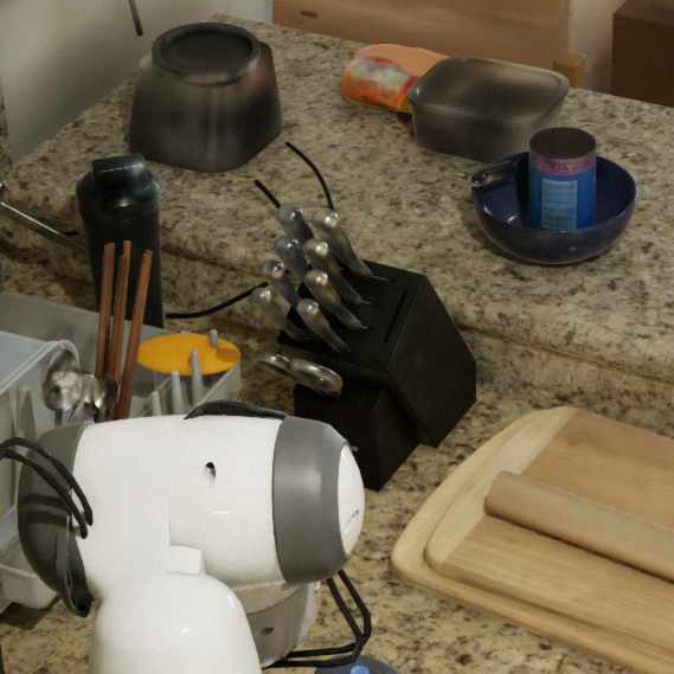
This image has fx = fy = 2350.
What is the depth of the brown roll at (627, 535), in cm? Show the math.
Real span ≈ 4.4 cm
Opposite edges: (619, 560), (635, 516)
Span in the image = √((635 − 619)² + (560 − 516)²) = 47 px
Distance = focal length × real span / span in the image = 2350 × 4.4 / 47 = 220.0 cm
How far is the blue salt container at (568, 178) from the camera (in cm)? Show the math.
Real span ≈ 7.0 cm
Opposite edges: (529, 178), (595, 179)
Span in the image = √((595 − 529)² + (179 − 178)²) = 66 px
Distance = focal length × real span / span in the image = 2350 × 7.0 / 66 = 249.2 cm
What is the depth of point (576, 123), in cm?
280.1
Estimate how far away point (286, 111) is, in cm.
284.7
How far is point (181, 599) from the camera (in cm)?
138.1
